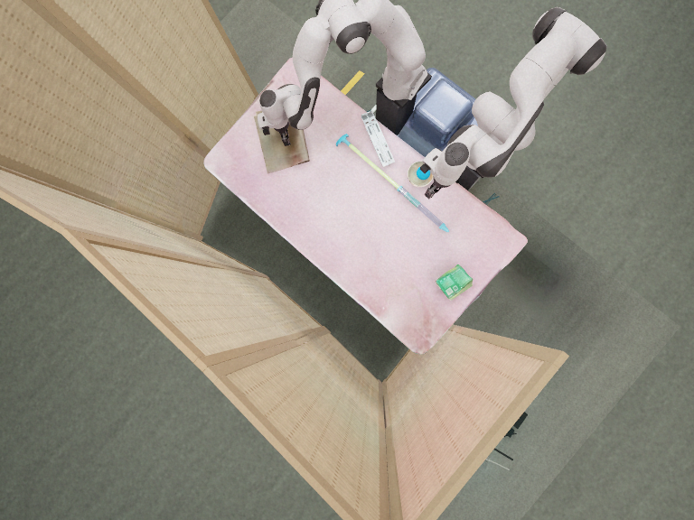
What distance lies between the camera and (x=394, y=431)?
1390mm

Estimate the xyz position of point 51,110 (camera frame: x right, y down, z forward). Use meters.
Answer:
(-0.978, -0.496, 1.290)

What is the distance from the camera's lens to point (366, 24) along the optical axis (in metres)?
1.243

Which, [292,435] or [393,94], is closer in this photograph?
[292,435]

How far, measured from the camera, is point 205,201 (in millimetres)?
2476

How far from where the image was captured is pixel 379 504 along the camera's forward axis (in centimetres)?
89.6

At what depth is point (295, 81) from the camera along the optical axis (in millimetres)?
1887

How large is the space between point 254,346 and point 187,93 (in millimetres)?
1446

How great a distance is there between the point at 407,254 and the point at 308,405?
2.933ft

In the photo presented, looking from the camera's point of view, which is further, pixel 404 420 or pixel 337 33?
pixel 404 420

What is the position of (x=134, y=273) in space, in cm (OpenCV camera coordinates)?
(-51.9, 3.2, 94.8)

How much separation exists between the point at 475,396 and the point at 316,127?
1.392 metres

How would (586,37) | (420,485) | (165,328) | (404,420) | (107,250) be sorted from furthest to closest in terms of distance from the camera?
(404,420) > (586,37) > (107,250) > (420,485) > (165,328)

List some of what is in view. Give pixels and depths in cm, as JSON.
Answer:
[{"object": "white folded laptop stand", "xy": [385, 151], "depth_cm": 180.4}, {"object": "green tissue pack", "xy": [458, 283], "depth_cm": 166.3}, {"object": "long tubular toy", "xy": [426, 211], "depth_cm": 174.3}, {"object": "pink tabletop", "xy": [335, 221], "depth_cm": 179.5}]

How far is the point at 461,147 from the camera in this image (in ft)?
3.745

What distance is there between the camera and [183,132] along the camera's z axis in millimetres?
2021

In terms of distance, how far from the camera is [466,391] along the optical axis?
1.054 metres

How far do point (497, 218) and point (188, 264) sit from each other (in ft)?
4.300
